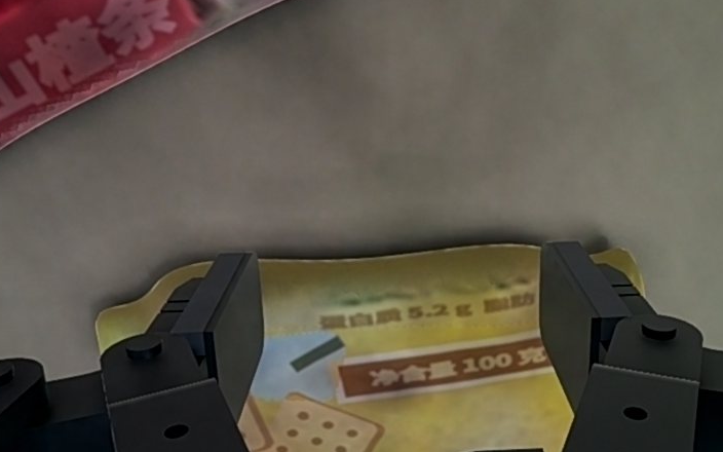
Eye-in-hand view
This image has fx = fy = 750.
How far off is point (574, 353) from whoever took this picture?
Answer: Around 4.9 inches.
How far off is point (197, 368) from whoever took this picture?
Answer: Around 4.1 inches.
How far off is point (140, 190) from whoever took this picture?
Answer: Around 7.9 inches.
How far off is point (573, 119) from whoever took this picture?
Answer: Around 7.4 inches.
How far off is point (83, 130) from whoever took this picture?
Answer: Around 7.6 inches.
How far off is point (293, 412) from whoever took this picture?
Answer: Around 8.0 inches.
